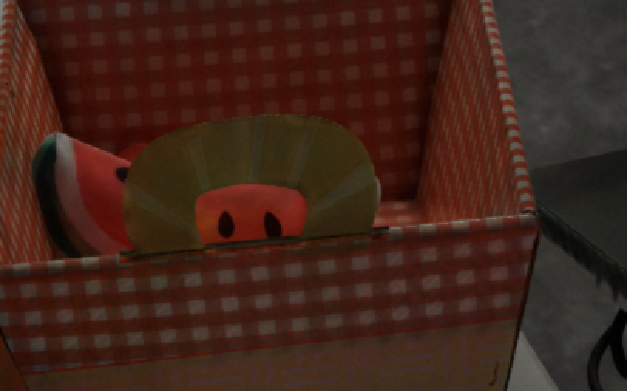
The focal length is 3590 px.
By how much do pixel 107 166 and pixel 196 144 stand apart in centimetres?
14.1

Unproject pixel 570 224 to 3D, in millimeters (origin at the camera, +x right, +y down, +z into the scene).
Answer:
(105, 12, 1473)

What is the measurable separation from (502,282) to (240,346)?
0.281ft

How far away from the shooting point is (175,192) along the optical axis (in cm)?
111.8

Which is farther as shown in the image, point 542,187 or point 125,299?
point 542,187

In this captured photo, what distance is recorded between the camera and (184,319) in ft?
3.705

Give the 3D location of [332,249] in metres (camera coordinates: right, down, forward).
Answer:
(0.006, 0.017, 1.118)

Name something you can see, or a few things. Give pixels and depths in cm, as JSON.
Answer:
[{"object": "red checkered basket", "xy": [93, 64], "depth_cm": 135.5}]

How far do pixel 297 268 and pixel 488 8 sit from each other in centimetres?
20.0

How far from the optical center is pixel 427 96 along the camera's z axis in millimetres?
1361

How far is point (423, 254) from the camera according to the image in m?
1.121

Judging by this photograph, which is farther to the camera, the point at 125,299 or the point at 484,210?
the point at 484,210

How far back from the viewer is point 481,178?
4.011ft

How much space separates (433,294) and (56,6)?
0.913 ft

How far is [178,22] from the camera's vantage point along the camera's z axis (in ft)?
4.440

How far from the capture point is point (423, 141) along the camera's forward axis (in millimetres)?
1362

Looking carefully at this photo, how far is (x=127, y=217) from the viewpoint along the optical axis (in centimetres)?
111.8

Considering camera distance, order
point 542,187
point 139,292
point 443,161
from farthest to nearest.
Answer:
point 542,187 > point 443,161 > point 139,292
